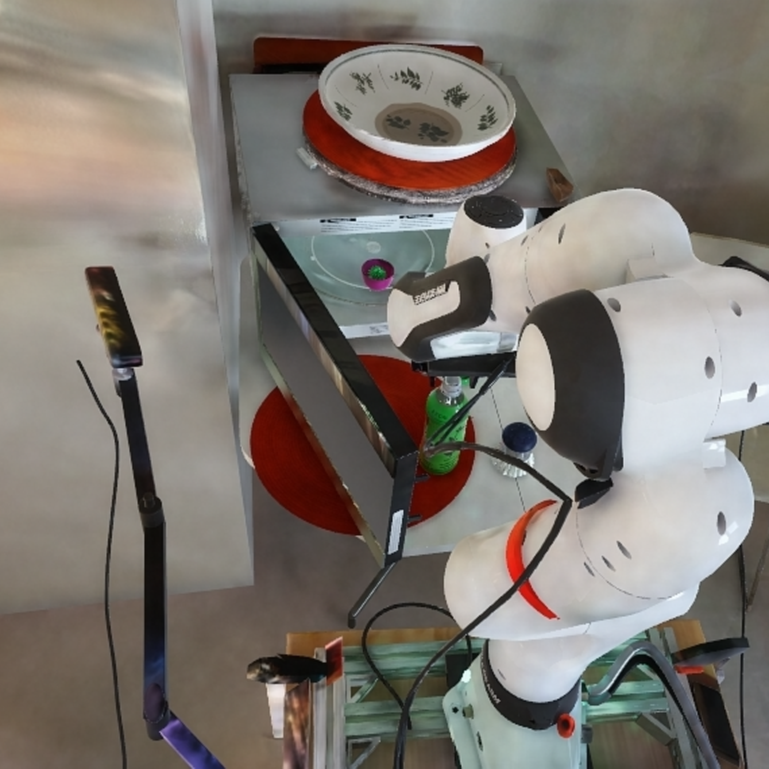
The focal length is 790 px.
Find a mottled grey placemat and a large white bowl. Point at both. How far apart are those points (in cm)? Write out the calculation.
Mottled grey placemat: at (493, 180), depth ~ 134.6 cm
Large white bowl: at (416, 107), depth ~ 142.8 cm
Gap in the image plane ~ 20.5 cm
Depth gap = 142.8 - 134.6 = 8.2 cm
Distance = sqrt(gap in the image plane**2 + depth gap**2) = sqrt(20.5**2 + 8.2**2) = 22.1 cm
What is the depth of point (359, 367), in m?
1.038
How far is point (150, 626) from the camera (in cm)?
82.7
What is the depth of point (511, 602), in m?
0.701
